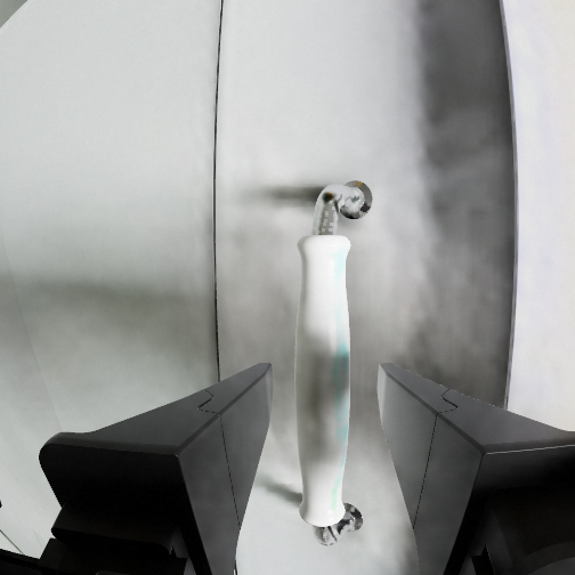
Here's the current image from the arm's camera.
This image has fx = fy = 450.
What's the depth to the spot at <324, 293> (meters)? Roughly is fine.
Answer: ~0.14 m
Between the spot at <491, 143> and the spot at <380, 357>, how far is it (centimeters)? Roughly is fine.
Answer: ~9 cm
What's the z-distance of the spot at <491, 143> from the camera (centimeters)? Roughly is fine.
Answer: ~13 cm
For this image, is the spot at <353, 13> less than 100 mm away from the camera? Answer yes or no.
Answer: no
